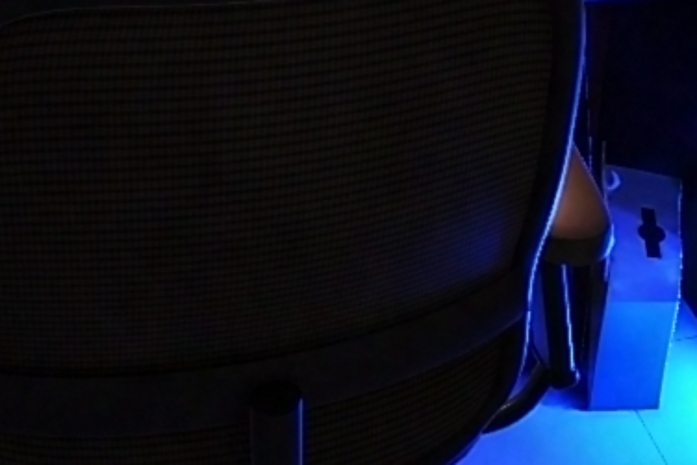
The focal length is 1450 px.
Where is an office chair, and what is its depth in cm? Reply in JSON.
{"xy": [145, 384], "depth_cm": 109.5}
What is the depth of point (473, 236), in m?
1.123
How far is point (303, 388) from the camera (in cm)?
113.9
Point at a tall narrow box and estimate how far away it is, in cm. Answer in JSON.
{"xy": [620, 378], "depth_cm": 205.1}
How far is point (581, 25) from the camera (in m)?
1.007
